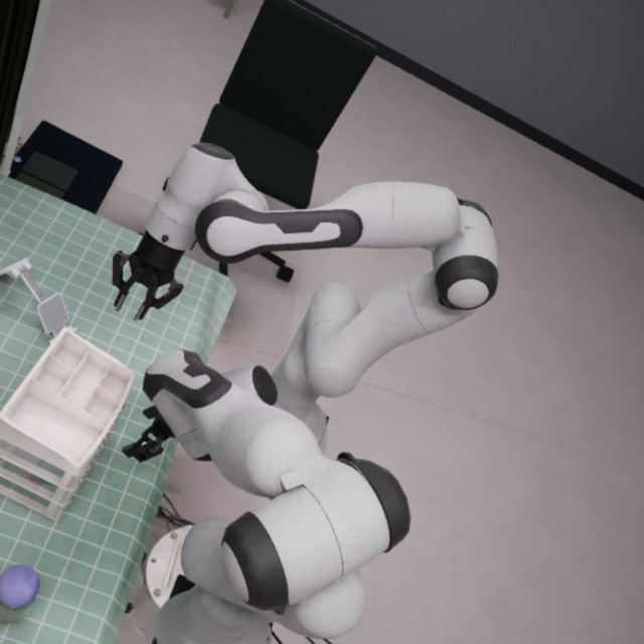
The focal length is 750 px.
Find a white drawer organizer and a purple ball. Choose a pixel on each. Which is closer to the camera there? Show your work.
White drawer organizer: pixel (87, 380), depth ≈ 134.3 cm
Purple ball: pixel (15, 583), depth ≈ 116.5 cm
Comparison: 116.5 < 134.3
Answer: purple ball
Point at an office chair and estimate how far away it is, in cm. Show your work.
Location: (284, 73)
Edge pixels: (230, 74), (333, 124)
Apparent span = √((333 - 230)² + (124 - 74)²) = 114 px
Real span ≈ 41.3 cm
Depth = focal length × real span / apparent span = 750 × 41.3 / 114 = 271.7 cm
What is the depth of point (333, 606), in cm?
84.1
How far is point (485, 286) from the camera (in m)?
1.208
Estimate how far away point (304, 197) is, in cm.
266.5
